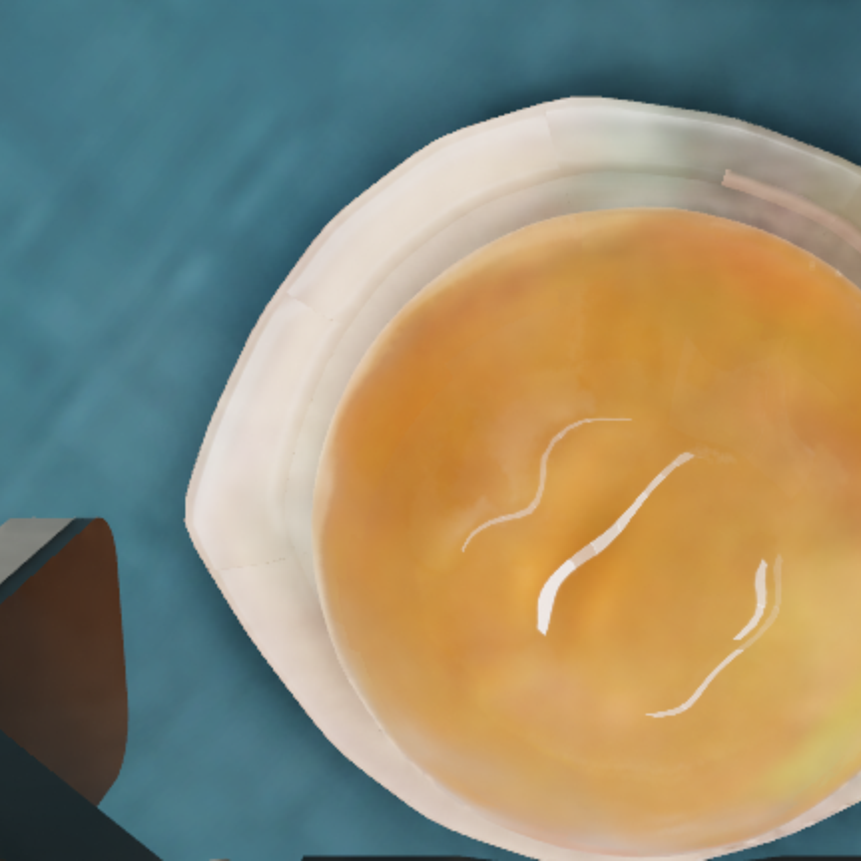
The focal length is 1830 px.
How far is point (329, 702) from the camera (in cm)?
21.5
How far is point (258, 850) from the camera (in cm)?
23.0
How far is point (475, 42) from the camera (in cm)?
20.7
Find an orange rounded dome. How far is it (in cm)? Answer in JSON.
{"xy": [700, 616], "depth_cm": 17.6}
